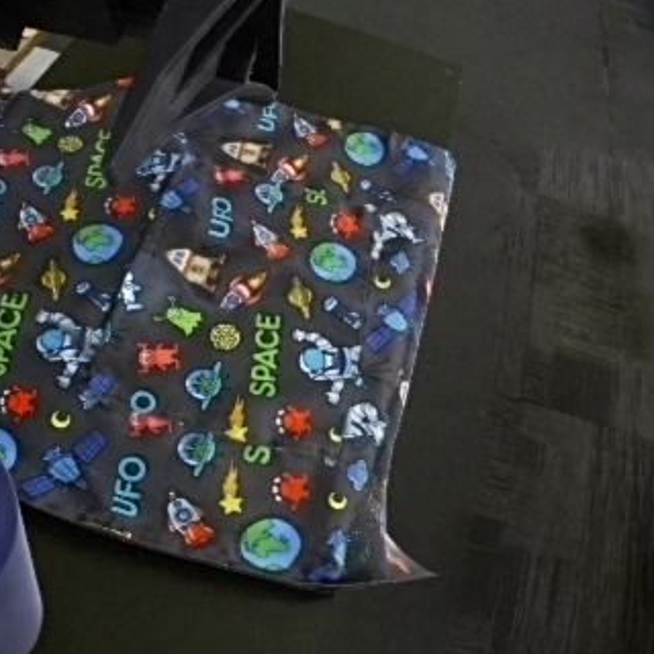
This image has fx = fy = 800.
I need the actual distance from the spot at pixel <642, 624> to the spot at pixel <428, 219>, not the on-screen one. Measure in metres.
1.044 m
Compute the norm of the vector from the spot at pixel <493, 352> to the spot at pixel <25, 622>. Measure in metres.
~1.338 m
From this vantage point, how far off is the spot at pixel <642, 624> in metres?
1.343 m.
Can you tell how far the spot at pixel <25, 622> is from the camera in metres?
0.366 m.
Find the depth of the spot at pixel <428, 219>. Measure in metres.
It's roughly 0.693 m from the lens.
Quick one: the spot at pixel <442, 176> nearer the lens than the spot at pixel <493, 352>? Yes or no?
Yes
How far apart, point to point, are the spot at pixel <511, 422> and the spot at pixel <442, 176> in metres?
Approximately 0.899 m.
